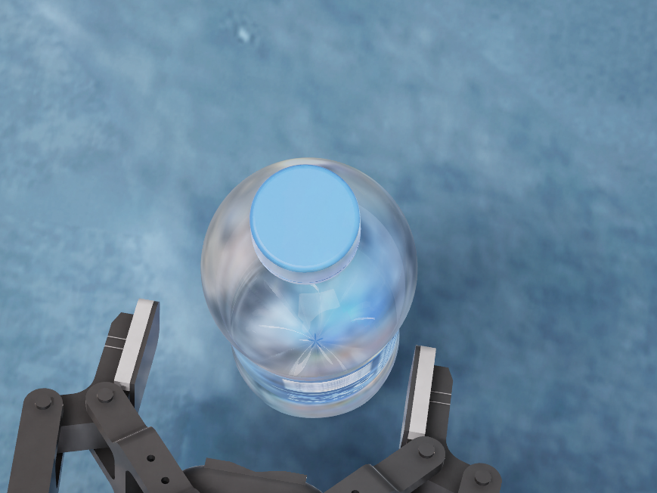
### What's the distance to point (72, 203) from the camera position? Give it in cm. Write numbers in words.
sixty-nine centimetres

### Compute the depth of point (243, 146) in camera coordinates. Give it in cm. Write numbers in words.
sixty-nine centimetres

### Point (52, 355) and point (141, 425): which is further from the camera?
point (52, 355)

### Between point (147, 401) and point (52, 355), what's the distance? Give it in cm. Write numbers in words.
four centimetres

